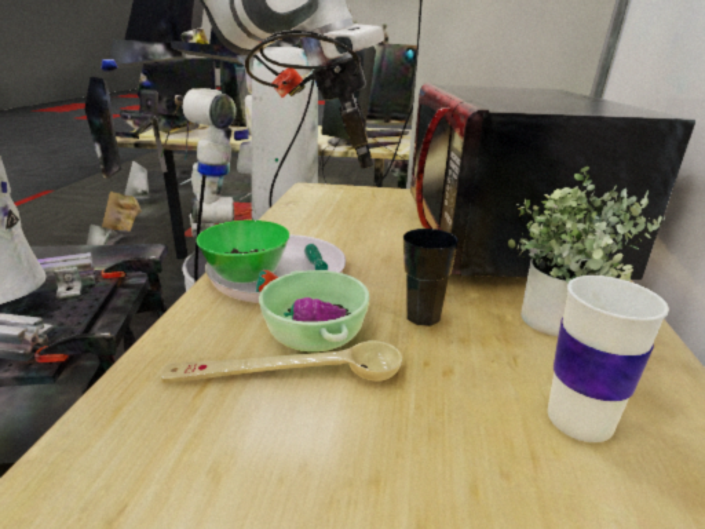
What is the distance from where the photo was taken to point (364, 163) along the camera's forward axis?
790mm

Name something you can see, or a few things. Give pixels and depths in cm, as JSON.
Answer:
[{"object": "potted plant", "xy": [543, 278], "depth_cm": 64.9}, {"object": "light green pot", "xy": [270, 296], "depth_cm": 69.0}, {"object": "white cup", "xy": [594, 408], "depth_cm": 47.0}, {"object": "black cup", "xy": [431, 250], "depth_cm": 62.5}, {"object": "wooden spoon", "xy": [380, 362], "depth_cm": 60.6}, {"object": "green bowl", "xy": [249, 230], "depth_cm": 87.8}]

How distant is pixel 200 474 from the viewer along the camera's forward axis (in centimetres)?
45.1

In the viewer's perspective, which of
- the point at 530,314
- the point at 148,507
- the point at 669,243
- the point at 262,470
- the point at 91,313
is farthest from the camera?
the point at 669,243

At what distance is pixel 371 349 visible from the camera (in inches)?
24.15

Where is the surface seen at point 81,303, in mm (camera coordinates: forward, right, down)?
(770, -447, 65)

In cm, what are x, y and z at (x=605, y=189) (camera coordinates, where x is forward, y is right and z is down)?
(73.0, 39.6, -11.7)

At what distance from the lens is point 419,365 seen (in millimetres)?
608

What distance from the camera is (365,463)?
0.465 m

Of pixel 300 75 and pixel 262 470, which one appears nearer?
pixel 262 470

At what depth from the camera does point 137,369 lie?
1.941 ft

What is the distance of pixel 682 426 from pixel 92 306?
0.836 m

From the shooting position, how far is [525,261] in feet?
2.563

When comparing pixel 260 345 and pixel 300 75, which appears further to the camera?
pixel 300 75

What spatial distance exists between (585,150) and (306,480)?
604mm

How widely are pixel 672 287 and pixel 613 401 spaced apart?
0.444 meters

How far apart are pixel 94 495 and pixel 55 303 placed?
1.465ft

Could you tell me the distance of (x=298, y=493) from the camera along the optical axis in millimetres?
433
